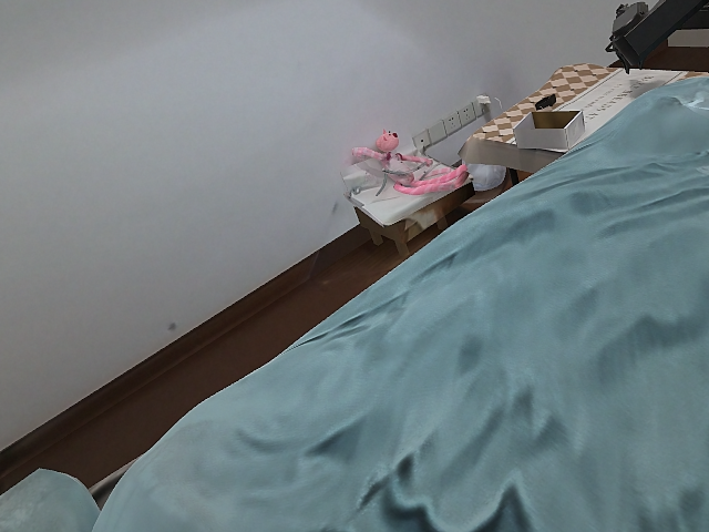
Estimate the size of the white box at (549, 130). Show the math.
True size: about 22.0 cm
Endpoints: (513, 130), (584, 130)
Size in pixels = 584 - 513 = 71 px
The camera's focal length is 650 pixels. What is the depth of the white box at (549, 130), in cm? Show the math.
Depth = focal length * true size / size in pixels = 650 * 22.0 / 71 = 201.4 cm
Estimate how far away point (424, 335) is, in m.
1.285
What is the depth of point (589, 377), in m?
1.112
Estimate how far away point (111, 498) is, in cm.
105.0
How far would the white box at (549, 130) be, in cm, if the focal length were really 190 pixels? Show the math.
Depth = focal length * true size / size in pixels = 190 * 22.0 / 71 = 58.9 cm
